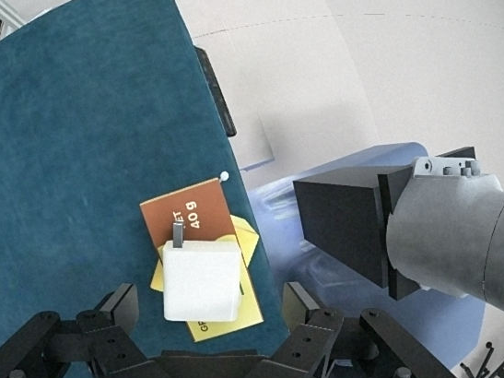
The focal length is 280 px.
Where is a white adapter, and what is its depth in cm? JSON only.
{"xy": [191, 269], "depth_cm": 16.8}
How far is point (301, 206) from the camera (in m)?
0.580
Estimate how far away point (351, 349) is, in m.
0.089
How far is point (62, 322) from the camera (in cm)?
9.6
